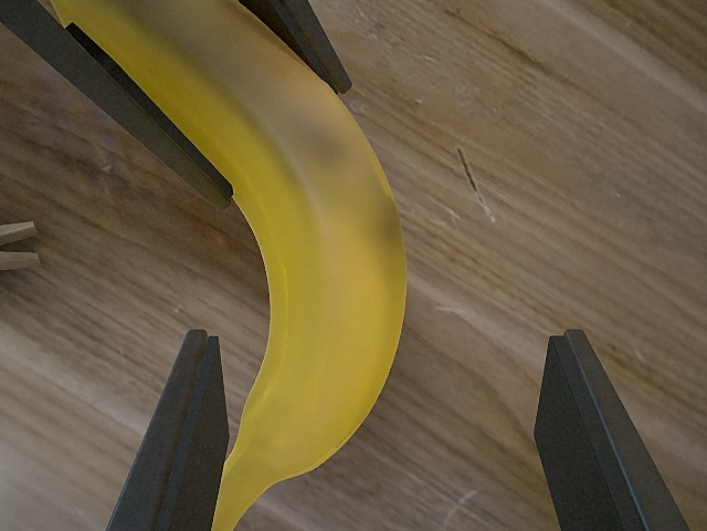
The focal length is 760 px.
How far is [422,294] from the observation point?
321 mm

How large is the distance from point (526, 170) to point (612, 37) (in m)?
0.101

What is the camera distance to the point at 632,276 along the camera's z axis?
35.5 cm

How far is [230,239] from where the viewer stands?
304 mm

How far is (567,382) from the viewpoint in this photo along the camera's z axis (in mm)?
144

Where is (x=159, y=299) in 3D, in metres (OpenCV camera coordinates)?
(-0.074, 0.013, 0.289)

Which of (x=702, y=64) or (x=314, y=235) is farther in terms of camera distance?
(x=702, y=64)

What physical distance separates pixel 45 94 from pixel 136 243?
0.071 metres

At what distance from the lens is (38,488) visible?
0.258 metres

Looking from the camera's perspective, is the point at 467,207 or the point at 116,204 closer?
the point at 116,204

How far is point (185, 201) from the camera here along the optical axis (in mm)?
304

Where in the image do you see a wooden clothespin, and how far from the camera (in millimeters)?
(14, 262), 271 millimeters

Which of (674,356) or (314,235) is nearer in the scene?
(314,235)

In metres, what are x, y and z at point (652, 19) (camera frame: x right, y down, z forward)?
(0.161, -0.133, 0.408)

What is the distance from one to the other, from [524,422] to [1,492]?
0.200 meters

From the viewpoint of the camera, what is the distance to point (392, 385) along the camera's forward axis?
305 mm

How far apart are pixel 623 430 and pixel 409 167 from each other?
8.67 inches

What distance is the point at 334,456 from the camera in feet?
0.952
